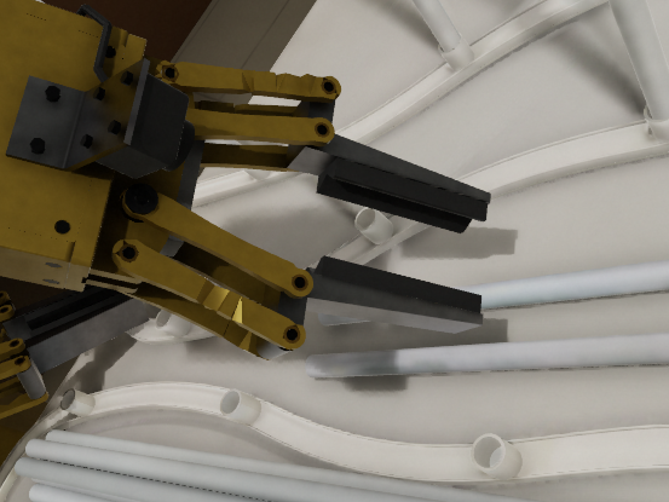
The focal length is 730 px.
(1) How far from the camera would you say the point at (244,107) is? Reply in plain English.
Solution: The point at (244,107) is at a depth of 29.0 centimetres.
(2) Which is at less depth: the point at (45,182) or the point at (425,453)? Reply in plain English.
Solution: Of the point at (45,182) and the point at (425,453), the lower depth value goes to the point at (45,182).
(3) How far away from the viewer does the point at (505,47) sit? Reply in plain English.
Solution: The point at (505,47) lies at roughly 39.6 centimetres from the camera.
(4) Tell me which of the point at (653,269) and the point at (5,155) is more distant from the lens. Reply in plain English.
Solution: Measured from the camera, the farther of the point at (653,269) and the point at (5,155) is the point at (653,269).
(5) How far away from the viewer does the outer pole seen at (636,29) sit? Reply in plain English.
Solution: The camera depth at the outer pole seen at (636,29) is 26.0 centimetres.
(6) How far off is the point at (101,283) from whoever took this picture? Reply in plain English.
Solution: The camera sees the point at (101,283) at a depth of 24.7 centimetres.
